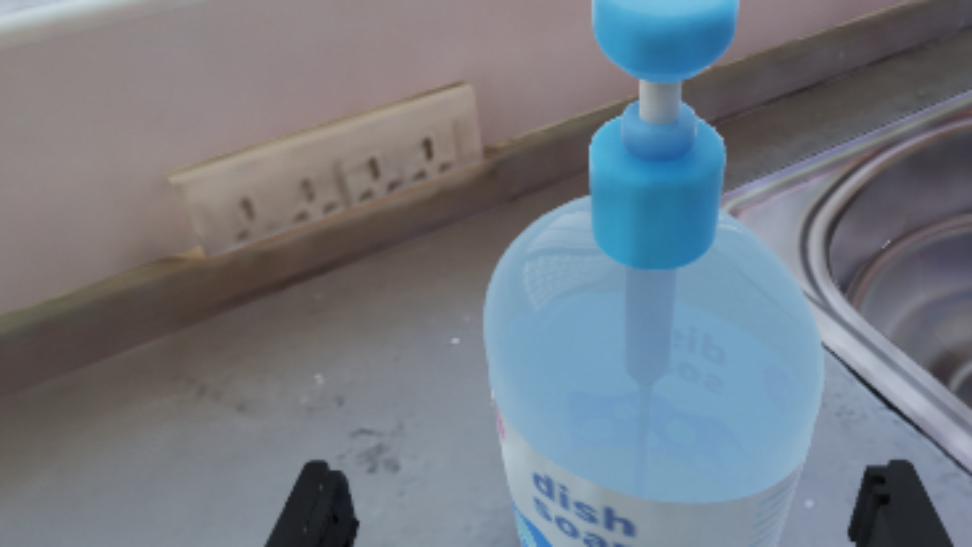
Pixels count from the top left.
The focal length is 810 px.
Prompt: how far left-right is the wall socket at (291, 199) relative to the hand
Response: Left by 18.6 centimetres.

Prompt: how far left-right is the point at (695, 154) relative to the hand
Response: Right by 2.3 centimetres.

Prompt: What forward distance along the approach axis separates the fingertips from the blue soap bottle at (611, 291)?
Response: 9.2 centimetres.

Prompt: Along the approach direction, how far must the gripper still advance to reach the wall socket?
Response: 34.9 centimetres.

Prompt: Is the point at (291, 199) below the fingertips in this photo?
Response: No.

